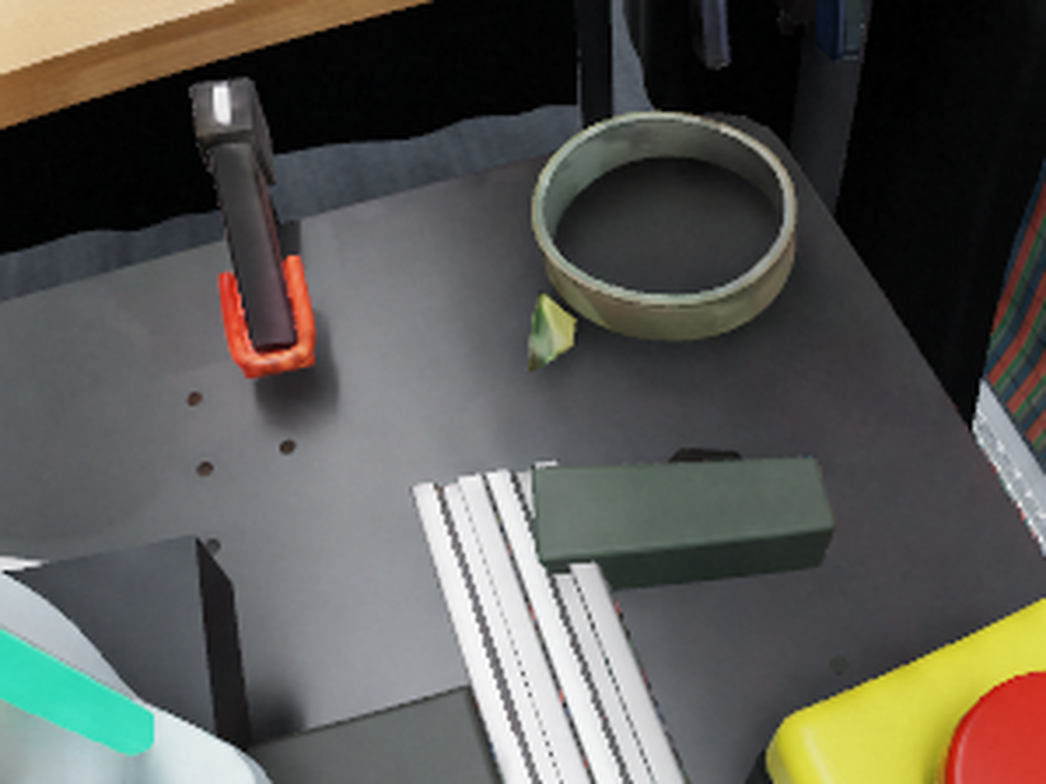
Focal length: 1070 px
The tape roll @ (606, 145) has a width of 79 millimeters.
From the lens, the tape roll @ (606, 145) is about 356 millimeters away.
